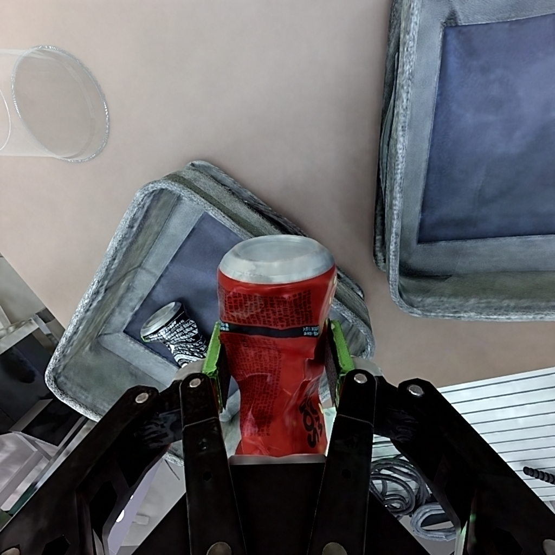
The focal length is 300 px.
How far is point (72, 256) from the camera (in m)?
0.356
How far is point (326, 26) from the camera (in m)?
0.226
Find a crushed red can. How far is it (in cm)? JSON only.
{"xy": [284, 379], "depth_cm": 14.5}
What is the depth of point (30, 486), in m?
1.281
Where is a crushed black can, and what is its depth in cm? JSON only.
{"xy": [186, 333], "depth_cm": 32.6}
